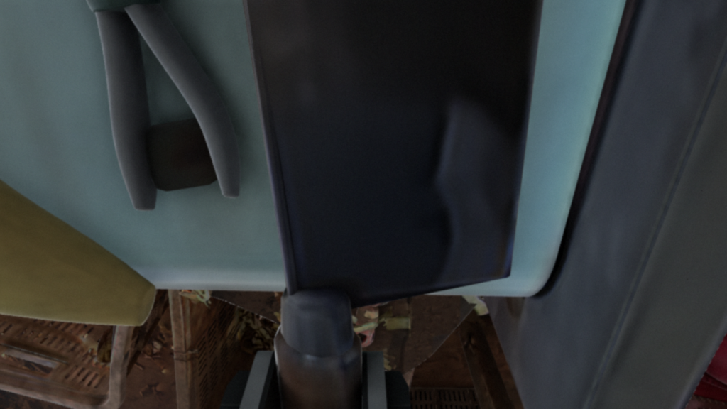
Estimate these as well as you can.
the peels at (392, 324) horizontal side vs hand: right
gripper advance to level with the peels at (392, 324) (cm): 27.1
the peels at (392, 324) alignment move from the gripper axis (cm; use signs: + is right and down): 5.2, 28.9
